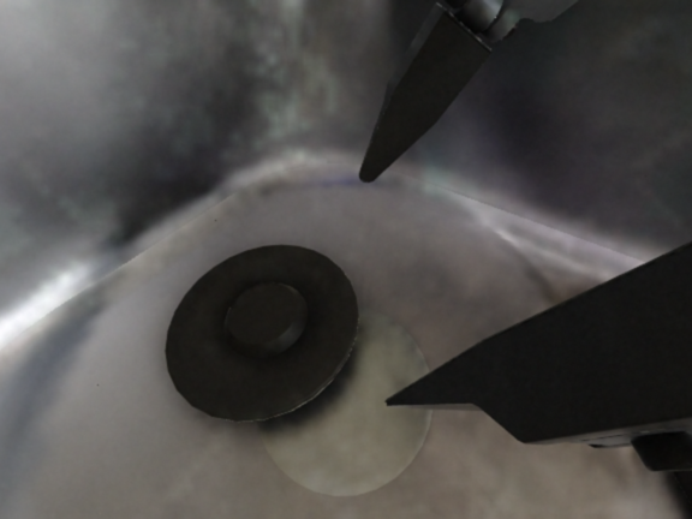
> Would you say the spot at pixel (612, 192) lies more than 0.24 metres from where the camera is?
no
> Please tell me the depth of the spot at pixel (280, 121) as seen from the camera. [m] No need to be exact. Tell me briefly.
It's roughly 0.21 metres from the lens.
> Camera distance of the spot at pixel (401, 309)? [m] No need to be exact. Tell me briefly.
Maybe 0.15 metres.
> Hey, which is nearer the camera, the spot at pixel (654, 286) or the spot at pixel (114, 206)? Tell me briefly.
The spot at pixel (654, 286).
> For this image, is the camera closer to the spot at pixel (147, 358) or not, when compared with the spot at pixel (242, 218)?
yes
